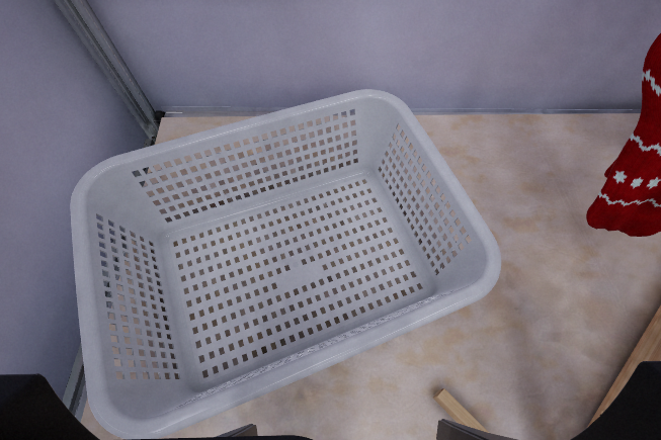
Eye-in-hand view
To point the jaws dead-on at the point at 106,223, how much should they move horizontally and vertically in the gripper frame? Left 9.2 in / up 0.5 in.
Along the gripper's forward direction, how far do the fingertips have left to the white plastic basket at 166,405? About 4.7 in.
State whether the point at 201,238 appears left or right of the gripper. Left.
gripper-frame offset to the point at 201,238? Left 6.9 in / down 1.3 in / forward 11.9 in.
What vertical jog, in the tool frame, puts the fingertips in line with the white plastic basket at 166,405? Down 4.3 in.
